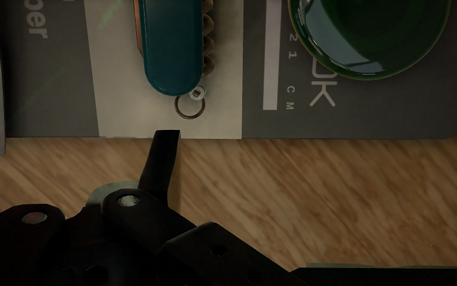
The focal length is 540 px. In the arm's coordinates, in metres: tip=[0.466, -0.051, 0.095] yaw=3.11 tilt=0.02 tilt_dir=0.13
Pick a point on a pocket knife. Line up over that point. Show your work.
Pocket knife: at (184, 50)
Spot straight below the gripper: (305, 107)
Error right in the image ≈ -0.043 m
Error up in the image ≈ 0.026 m
Image right, in the arm's axes = (cos(yaw), sin(yaw)) = (cos(3.11), sin(3.11)) = (-1.000, 0.032)
Image up, in the arm's axes = (-sin(yaw), cos(yaw)) = (-0.032, -1.000)
Move = error right · image right + error up · image up = -0.043 · (-1.000, 0.032) + 0.026 · (-0.032, -1.000) = (0.042, -0.027) m
Target = tip + move = (0.466, -0.051) + (0.042, -0.027) = (0.508, -0.078) m
Length of the move = √(0.042² + (-0.027)²) = 0.050 m
Lined up before the move (within 0.02 m)? 0.050 ≥ 0.02, so no
